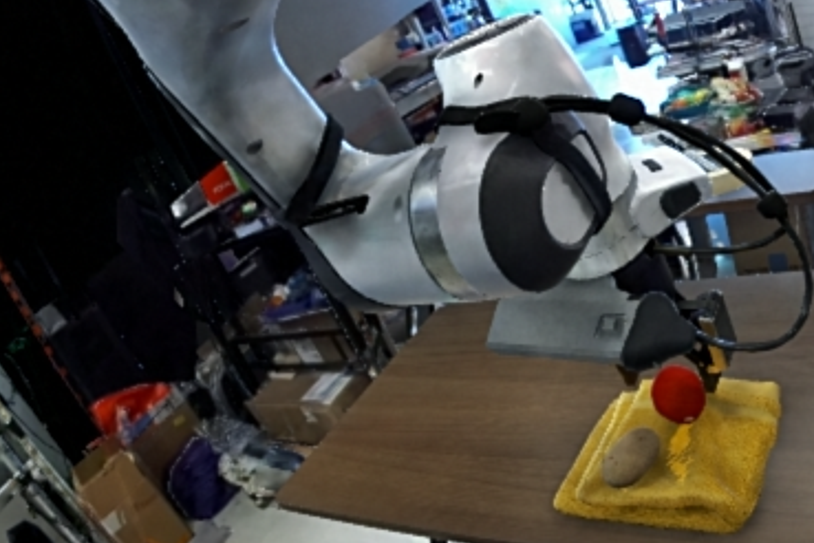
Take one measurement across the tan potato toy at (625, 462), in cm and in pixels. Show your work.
Actual size ≈ 6.1 cm
Opposite edges: (605, 483), (656, 432)
Size in pixels = √((656 - 605)² + (483 - 432)²) = 72 px
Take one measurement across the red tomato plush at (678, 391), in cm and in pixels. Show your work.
Actual size ≈ 5.1 cm
Opposite edges: (678, 366), (678, 423)
Size in pixels = 423 - 366 = 57 px
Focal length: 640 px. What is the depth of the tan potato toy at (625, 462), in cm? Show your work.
Distance from the camera = focal length · actual size / size in pixels = 640 · 6.1 / 72 = 54.2 cm
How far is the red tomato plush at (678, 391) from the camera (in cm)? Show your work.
Distance from the camera = focal length · actual size / size in pixels = 640 · 5.1 / 57 = 57.3 cm
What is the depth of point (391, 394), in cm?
89.0
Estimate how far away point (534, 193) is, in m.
0.305
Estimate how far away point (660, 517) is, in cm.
51.1
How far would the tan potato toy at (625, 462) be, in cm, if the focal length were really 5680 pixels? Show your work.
Distance from the camera = focal length · actual size / size in pixels = 5680 · 6.1 / 72 = 481.2 cm
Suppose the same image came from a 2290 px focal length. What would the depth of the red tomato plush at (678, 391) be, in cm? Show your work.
Distance from the camera = focal length · actual size / size in pixels = 2290 · 5.1 / 57 = 204.9 cm
